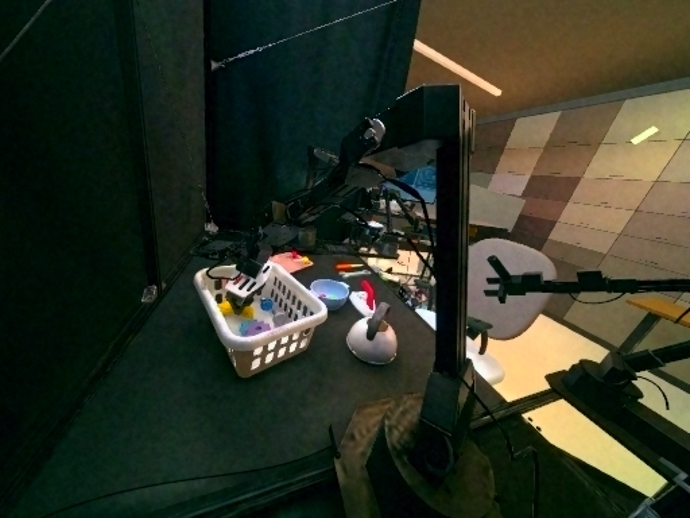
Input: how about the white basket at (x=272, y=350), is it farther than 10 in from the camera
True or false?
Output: true
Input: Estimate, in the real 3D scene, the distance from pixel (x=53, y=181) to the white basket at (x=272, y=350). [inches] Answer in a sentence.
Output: The distance is about 14.4 in.
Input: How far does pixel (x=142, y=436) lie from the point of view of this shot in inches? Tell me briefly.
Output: About 11.1 in from the camera.
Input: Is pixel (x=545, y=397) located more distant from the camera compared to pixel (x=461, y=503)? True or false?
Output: true
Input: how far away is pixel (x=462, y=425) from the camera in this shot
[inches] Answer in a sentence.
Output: The depth is 8.4 in.
